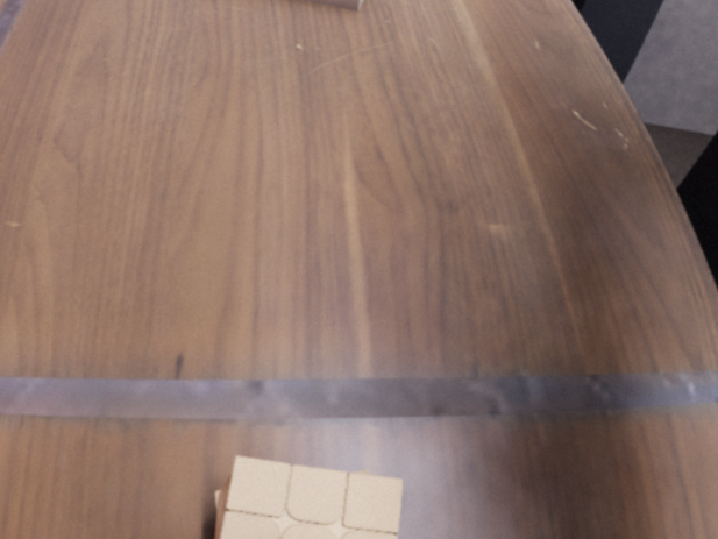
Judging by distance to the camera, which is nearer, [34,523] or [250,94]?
[34,523]

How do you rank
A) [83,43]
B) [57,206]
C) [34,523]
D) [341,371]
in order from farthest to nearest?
[83,43]
[57,206]
[341,371]
[34,523]

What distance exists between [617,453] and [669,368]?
0.061 meters

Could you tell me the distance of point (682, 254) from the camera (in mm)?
330

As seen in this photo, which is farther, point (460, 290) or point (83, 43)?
point (83, 43)

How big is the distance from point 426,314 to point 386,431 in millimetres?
61

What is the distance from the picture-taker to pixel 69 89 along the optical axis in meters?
0.346

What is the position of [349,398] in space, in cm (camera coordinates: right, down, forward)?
(-0.4, 5.5, 25.5)

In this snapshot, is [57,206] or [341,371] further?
[57,206]

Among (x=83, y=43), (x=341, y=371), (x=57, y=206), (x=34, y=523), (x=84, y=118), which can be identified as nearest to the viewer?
(x=34, y=523)

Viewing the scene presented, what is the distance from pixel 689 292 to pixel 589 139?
0.119 meters

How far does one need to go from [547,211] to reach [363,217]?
10.6 centimetres

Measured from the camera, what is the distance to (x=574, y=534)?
233 mm

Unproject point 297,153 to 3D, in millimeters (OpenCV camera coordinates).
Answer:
(-33, -65, 331)

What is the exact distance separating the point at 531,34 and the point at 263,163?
250 millimetres

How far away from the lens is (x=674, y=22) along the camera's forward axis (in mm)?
1483

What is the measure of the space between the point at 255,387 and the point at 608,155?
26.7cm

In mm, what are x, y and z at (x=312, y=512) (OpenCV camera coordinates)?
(-13, 74, 175)

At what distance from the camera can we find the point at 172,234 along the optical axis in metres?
0.291

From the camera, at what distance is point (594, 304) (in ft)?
0.984

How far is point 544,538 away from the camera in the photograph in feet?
0.757

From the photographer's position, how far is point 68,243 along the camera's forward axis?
28.1 cm

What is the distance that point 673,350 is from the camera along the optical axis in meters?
0.291
